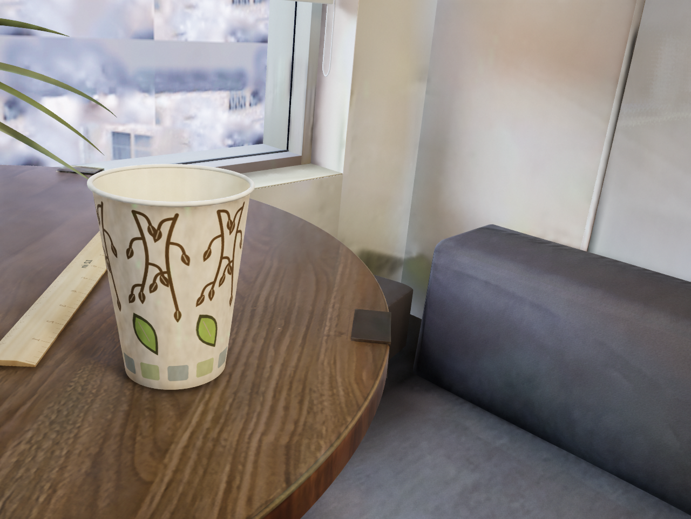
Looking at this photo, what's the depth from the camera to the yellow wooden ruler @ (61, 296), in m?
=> 0.48 m
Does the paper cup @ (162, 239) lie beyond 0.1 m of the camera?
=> yes
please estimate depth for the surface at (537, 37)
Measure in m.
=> 1.71 m
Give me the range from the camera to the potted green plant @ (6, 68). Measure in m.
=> 0.60 m
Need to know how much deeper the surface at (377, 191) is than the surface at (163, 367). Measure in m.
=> 1.57 m
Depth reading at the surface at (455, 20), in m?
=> 1.86 m
